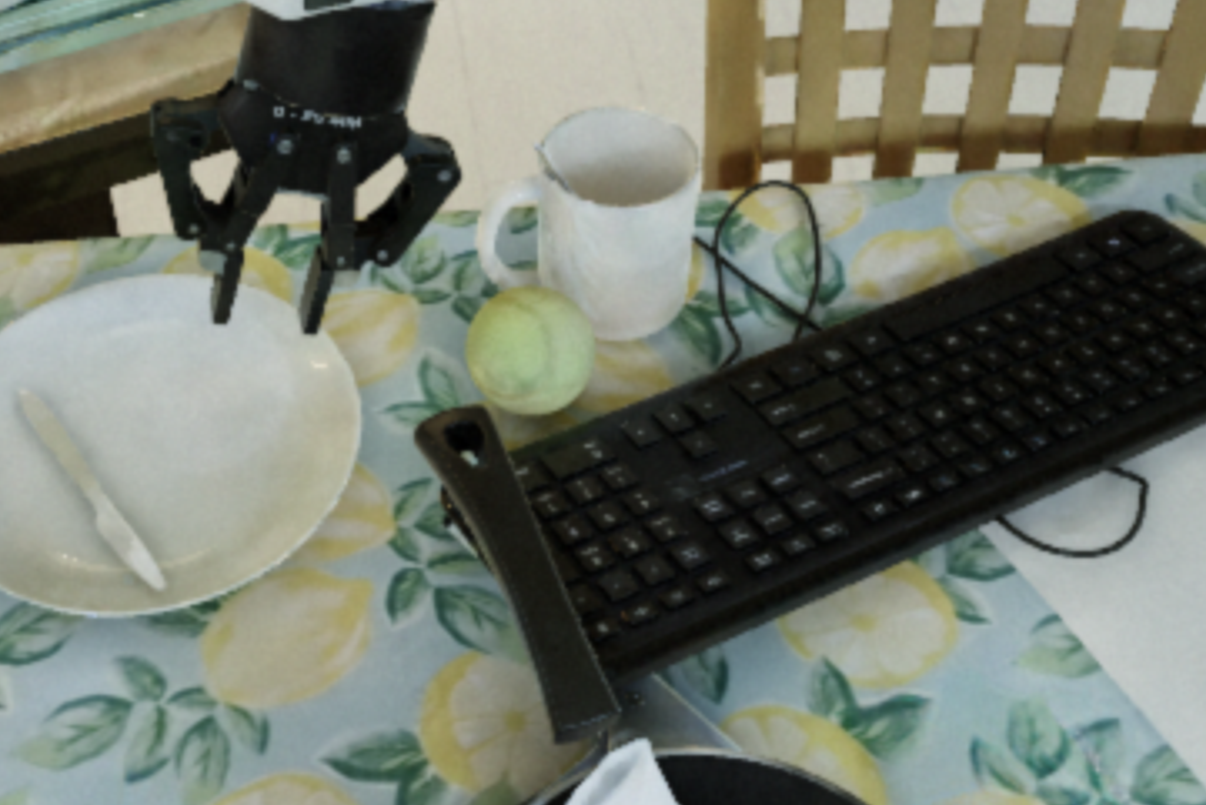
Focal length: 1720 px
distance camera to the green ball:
0.849 meters.
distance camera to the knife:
0.882 meters.
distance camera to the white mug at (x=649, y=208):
0.856 meters.
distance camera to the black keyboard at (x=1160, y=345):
0.863 meters.
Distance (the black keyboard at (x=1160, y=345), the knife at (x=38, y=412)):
0.569 meters.
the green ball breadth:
0.065 meters.
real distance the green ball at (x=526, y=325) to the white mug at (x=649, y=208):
0.085 meters.
